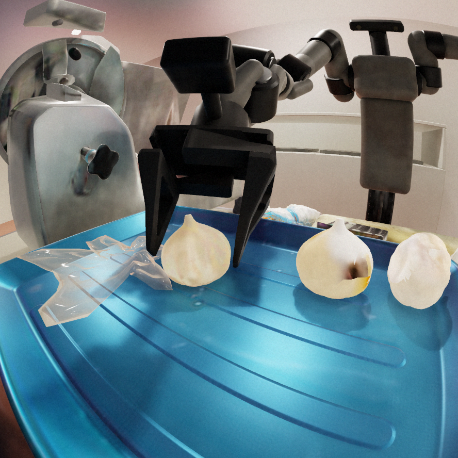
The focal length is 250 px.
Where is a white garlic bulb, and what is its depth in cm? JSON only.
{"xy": [192, 246], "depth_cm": 14.7}
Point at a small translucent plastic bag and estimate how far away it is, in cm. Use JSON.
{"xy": [92, 271], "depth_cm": 16.8}
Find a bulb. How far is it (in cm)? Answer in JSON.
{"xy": [347, 262], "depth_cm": 11.7}
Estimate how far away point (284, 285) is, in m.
0.154
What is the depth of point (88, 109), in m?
0.296
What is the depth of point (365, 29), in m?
0.454
